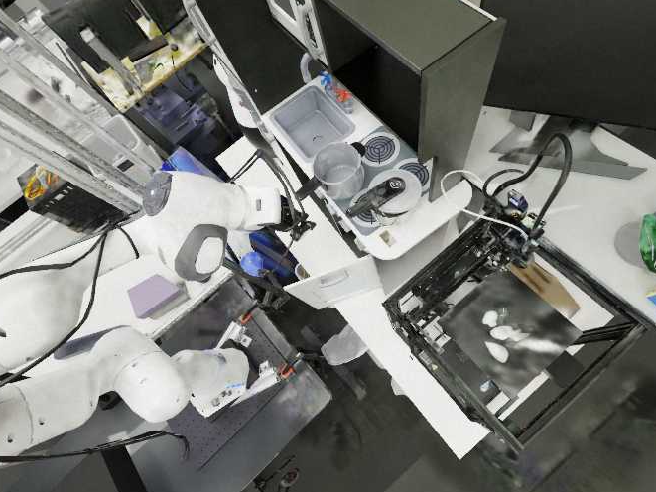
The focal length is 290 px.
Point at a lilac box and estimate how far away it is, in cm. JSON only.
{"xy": [140, 300], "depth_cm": 149.6}
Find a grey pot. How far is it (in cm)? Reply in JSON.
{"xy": [342, 184], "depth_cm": 71.8}
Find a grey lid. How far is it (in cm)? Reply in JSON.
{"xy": [395, 184], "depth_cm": 68.6}
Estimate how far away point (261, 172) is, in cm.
154.4
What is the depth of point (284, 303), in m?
2.25
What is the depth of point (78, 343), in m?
1.53
